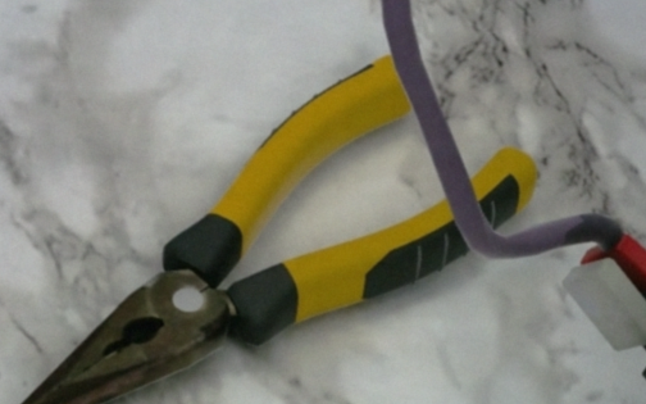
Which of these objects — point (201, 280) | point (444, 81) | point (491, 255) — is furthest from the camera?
point (444, 81)

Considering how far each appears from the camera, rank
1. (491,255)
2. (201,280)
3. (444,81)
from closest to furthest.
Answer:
(491,255), (201,280), (444,81)

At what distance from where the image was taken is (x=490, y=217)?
0.896 metres

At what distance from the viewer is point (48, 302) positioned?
2.890 feet

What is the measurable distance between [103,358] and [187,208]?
6.5 centimetres

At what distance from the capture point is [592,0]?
970 millimetres

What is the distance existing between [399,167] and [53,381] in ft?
0.400

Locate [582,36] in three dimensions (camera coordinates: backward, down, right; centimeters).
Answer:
(-96.0, -4.5, 7.0)

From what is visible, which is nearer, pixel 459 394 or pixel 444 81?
pixel 459 394

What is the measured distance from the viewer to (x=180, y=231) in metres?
0.900

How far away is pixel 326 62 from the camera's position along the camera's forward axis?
94.5cm

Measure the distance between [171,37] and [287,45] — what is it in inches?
1.22

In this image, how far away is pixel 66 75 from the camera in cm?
93.3

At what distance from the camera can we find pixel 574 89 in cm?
94.6

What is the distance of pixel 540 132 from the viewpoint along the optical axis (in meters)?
0.935

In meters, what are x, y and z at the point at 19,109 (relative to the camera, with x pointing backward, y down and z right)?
(-0.923, -0.024, -0.079)

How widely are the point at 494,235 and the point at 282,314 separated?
0.513 ft

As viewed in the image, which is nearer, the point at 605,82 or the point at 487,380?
the point at 487,380

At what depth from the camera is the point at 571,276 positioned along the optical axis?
0.770 m

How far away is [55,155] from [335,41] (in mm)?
86

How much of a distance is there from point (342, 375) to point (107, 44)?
125mm

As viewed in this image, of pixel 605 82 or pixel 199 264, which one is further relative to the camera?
pixel 605 82

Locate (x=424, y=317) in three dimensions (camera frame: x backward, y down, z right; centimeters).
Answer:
(-88.9, 2.9, 2.5)
